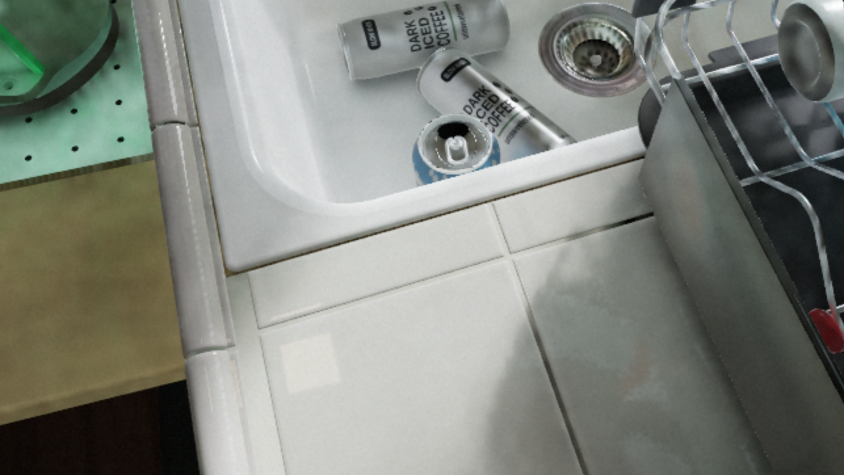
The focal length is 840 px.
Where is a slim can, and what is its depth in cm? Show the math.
Location: (431, 25)
Edges: (342, 52), (507, 17)
Size in pixels = √((507 - 342)² + (52 - 17)²) = 169 px
Physical size ≈ 15.4 cm
Distance = focal length · physical size / size in pixels = 840 · 15.4 / 169 = 76.5 cm
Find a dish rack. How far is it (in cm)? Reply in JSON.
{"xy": [684, 197], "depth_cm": 44.0}
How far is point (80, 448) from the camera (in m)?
1.31
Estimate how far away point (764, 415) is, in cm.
41.4
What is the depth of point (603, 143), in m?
0.54
